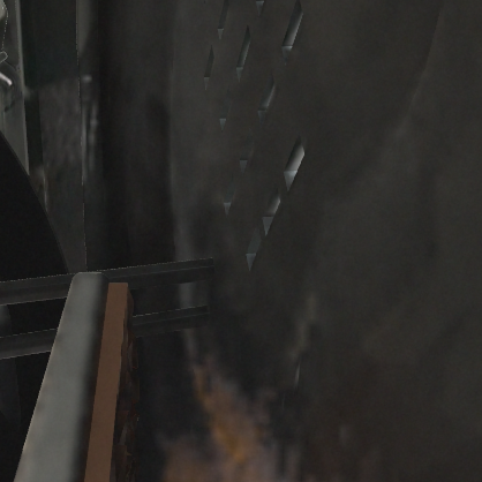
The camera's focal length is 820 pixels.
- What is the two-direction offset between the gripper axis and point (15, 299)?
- Move 4.0 centimetres left and 2.1 centimetres down.
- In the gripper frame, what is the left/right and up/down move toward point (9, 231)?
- It's 6.0 centimetres left and 5.8 centimetres down.
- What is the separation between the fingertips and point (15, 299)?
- My estimate: 6.2 centimetres.
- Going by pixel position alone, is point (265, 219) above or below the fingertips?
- Point (265, 219) appears above the fingertips in the photo.
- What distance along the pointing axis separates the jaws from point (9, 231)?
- 12.8 centimetres from the fingertips.
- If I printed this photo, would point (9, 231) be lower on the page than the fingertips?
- No.
